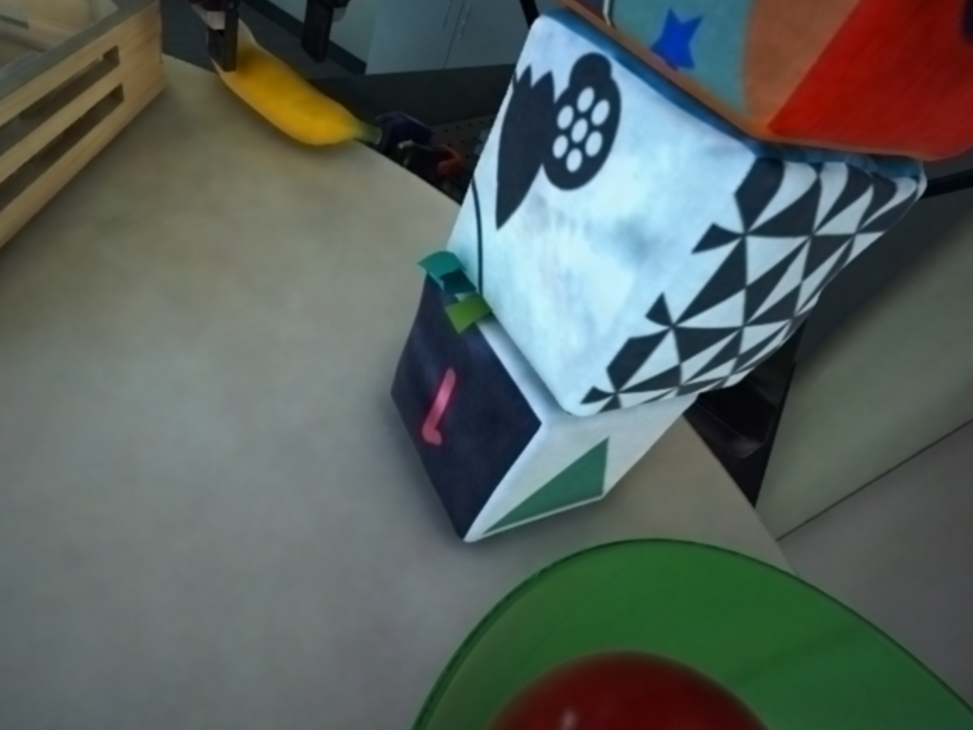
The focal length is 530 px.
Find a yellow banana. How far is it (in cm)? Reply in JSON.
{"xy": [253, 83], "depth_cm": 35.5}
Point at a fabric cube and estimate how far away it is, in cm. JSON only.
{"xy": [616, 162], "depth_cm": 11.9}
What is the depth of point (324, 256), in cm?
29.7
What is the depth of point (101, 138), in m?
0.297
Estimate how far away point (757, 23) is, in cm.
8.9
